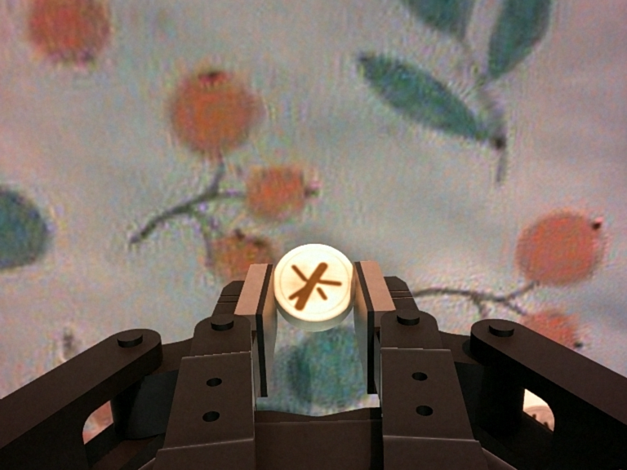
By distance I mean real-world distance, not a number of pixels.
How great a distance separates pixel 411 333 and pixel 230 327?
0.125ft

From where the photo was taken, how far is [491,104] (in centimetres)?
16.5

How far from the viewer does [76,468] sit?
0.093 meters

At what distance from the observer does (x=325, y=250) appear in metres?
0.159

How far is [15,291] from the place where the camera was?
0.185 m

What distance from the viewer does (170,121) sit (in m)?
0.167

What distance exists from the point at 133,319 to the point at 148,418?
0.086 metres

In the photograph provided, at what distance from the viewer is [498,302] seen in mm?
187

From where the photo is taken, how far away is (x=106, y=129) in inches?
6.59

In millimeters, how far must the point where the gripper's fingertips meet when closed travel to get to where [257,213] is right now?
39

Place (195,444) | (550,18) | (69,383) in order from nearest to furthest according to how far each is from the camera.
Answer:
(195,444) < (69,383) < (550,18)

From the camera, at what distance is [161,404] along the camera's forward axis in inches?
4.32

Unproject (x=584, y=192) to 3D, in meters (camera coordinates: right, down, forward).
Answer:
(0.088, -0.014, 0.173)

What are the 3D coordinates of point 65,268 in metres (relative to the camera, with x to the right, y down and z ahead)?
(-0.084, 0.011, 0.183)

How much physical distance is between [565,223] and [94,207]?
155 millimetres

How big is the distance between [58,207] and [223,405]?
12.3 cm

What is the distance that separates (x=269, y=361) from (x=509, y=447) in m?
0.059

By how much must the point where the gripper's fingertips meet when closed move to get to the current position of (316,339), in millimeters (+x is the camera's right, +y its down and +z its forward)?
(0, 18, 37)

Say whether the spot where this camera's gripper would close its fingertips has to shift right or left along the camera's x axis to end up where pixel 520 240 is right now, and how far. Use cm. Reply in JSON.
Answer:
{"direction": "right", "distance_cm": 6.9}

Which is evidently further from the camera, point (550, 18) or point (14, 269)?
point (14, 269)

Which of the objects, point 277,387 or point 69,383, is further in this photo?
point 277,387

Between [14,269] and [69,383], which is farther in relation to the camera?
[14,269]

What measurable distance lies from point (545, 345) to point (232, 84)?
0.114 metres

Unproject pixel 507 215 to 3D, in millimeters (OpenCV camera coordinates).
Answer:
(64, -6, 176)

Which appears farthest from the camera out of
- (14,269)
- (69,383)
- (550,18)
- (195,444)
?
(14,269)

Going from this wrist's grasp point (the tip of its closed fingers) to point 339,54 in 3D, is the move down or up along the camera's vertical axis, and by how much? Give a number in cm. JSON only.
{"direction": "up", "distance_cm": 7.4}

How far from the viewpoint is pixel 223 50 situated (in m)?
0.160
